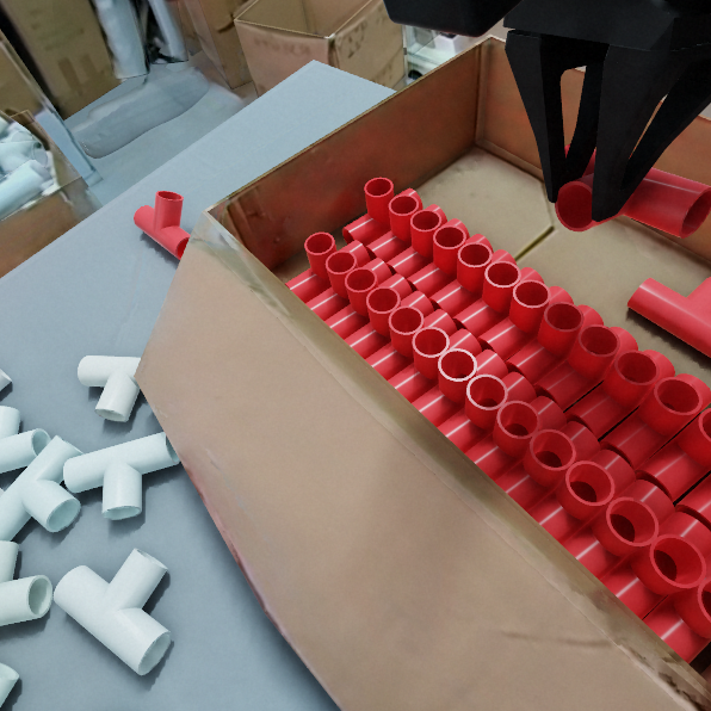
The difference in camera distance, the point at (57, 80) minus the red tee at (638, 517), is 135.5 cm.
The difference in camera distance, the point at (401, 98) minus the white tee at (124, 504), is 7.0 cm.
The difference in camera distance, the point at (209, 309) minus the point at (368, 378), is 6.4 cm.
The scene depth at the point at (148, 465) is 34.1 cm.
